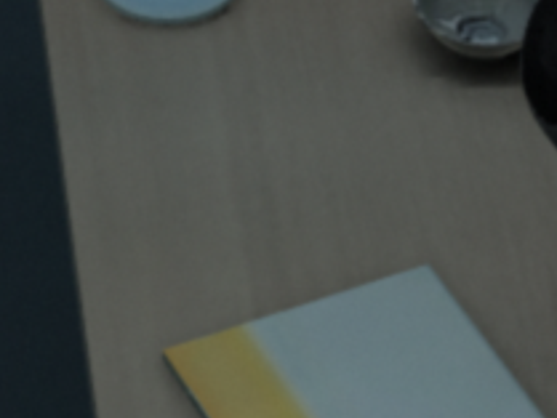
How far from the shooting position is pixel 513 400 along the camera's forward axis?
2.221 metres

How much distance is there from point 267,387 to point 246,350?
2.7 cm

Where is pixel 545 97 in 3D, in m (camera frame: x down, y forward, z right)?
(-0.045, 1.866, 0.106)

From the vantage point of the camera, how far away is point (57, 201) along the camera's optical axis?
360.2 centimetres

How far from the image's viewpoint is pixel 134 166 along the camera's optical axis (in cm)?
234.6

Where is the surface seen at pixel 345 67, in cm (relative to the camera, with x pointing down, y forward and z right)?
(-7.3, 240.5, 3.4)

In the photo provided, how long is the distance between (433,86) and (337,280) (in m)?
0.154

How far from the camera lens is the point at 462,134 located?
237.0 cm

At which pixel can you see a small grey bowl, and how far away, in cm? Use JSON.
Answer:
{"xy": [457, 9], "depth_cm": 242.4}

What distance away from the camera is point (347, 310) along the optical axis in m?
2.263

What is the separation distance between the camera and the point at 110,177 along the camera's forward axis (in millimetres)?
2339

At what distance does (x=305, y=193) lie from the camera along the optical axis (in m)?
2.335

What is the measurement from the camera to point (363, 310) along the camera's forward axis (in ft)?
7.425
